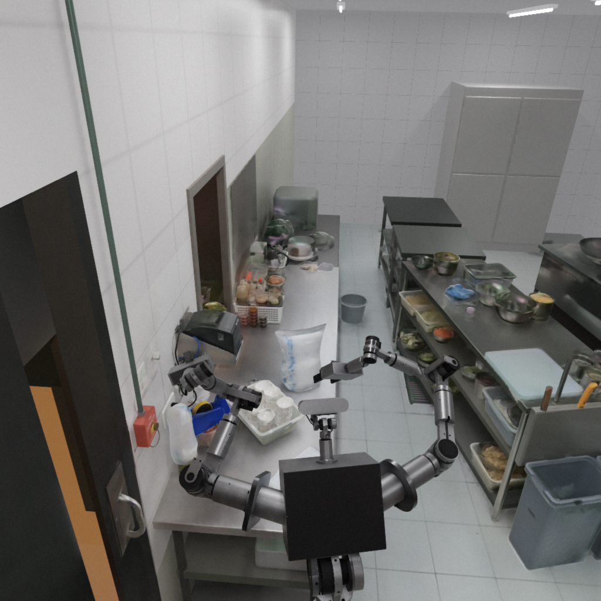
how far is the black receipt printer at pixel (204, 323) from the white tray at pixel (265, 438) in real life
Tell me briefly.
About 55 centimeters, straight-line.
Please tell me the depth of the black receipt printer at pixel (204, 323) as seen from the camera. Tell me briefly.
188 centimeters from the camera.
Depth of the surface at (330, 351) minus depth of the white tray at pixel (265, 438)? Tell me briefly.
67 centimeters more distance.
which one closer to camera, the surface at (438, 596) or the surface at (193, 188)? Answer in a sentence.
The nearer one is the surface at (193, 188).
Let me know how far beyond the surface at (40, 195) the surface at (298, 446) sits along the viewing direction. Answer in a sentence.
The gap is 109 centimeters.
